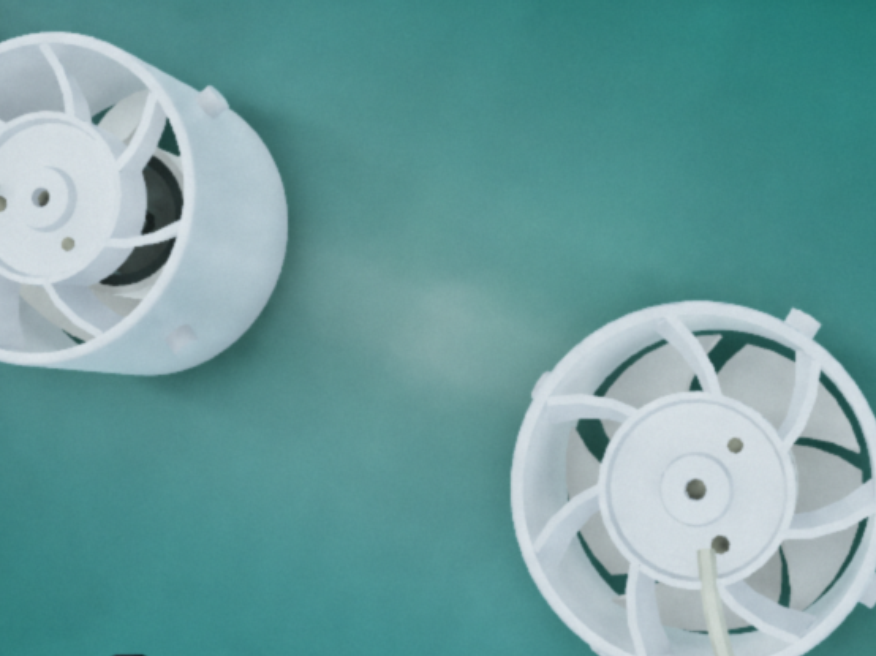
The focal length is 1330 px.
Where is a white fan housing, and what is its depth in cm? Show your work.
Location: (56, 222)
Edge pixels: (118, 47), (118, 372)
Size in pixels = 372 − 47 = 325 px
Actual size ≈ 4.9 cm
Depth = focal length × actual size ÷ size in pixels = 1330 × 4.9 ÷ 325 = 20.1 cm
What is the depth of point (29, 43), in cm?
19.8
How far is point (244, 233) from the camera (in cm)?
20.8
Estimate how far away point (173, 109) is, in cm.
19.3
